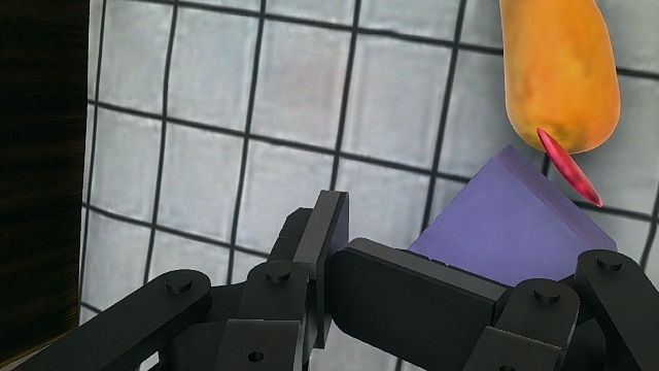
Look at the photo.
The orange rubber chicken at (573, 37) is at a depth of 7.4in.
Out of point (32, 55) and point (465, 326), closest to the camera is point (465, 326).
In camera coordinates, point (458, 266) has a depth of 8.1in.
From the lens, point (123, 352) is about 4.5in away.
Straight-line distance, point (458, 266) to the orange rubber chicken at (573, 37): 2.9in.
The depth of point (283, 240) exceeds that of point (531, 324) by 1.4in.
